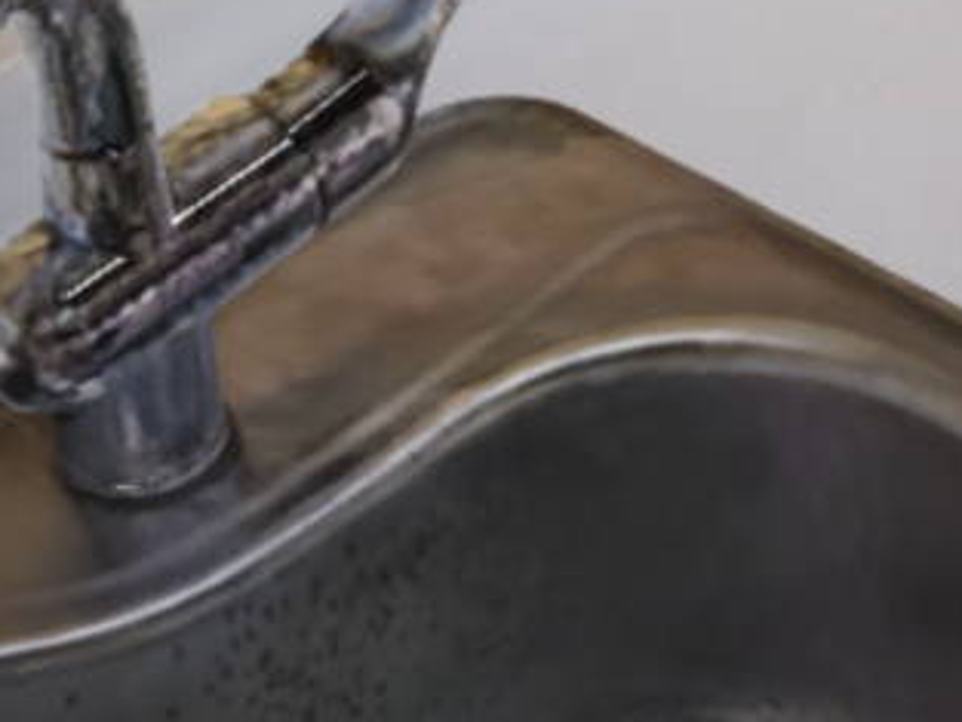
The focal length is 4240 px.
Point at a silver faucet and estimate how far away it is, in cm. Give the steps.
Position in the image: (210, 216)
Endpoints: (54, 463), (216, 95)
Size in the image = sqrt((216 - 54)^2 + (463 - 95)^2) = 402 px
True size: about 11.6 cm
Depth = focal length * true size / size in the image = 4240 * 11.6 / 402 = 122.3 cm
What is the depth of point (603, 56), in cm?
138.1
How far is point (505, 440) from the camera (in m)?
1.262
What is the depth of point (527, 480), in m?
1.273
